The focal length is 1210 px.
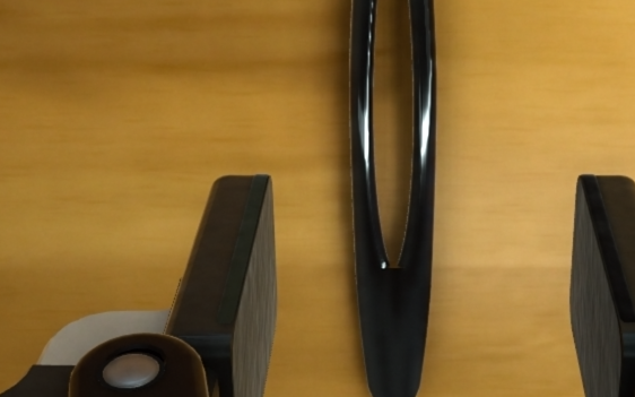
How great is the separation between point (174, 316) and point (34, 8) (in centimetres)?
9.4

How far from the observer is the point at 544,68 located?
19.7 centimetres

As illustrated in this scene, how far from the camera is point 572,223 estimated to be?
20.4 centimetres

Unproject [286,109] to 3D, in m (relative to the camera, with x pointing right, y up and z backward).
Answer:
(-0.005, 0.015, -0.201)

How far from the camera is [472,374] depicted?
0.214m

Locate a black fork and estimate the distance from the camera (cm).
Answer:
(393, 284), 20.4 cm

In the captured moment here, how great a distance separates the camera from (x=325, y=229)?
207mm

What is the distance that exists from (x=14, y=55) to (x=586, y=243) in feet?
0.348

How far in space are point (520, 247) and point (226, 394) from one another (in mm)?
98

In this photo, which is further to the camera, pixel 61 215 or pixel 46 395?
pixel 61 215

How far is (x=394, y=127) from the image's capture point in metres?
0.201

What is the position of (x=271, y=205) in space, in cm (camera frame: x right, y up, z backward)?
(-0.6, -0.1, -15.0)

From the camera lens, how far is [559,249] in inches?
8.10

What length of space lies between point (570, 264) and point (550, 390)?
0.079ft

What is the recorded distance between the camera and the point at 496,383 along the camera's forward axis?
214 millimetres

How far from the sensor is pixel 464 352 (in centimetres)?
21.3
